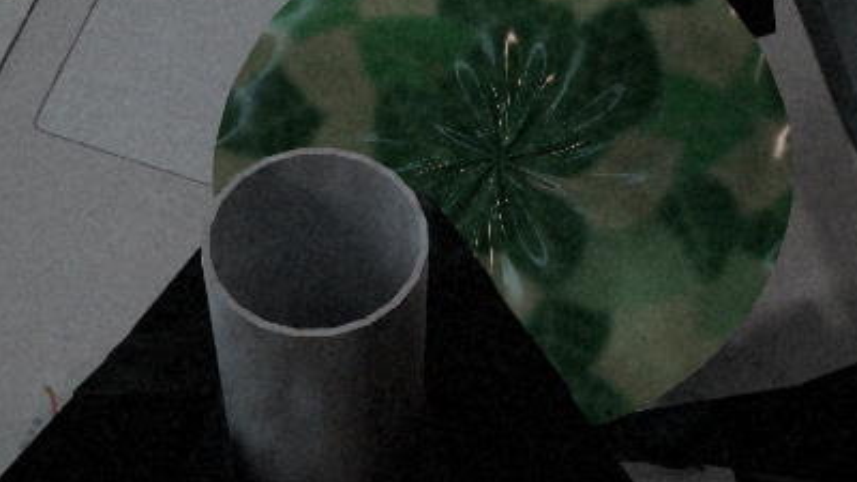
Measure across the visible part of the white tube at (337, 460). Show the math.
Real size ≈ 1.1 cm
Edges: (233, 460), (419, 460)
Apparent size = 419 − 233 = 186 px
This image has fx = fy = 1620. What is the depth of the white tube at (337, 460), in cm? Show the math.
Distance = focal length × real size / apparent size = 1620 × 1.1 / 186 = 9.6 cm
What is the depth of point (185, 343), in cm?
9.7
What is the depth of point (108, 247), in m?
0.382
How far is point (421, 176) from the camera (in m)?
0.260
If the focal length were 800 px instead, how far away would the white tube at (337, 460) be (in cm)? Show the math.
Distance = focal length × real size / apparent size = 800 × 1.1 / 186 = 4.7 cm
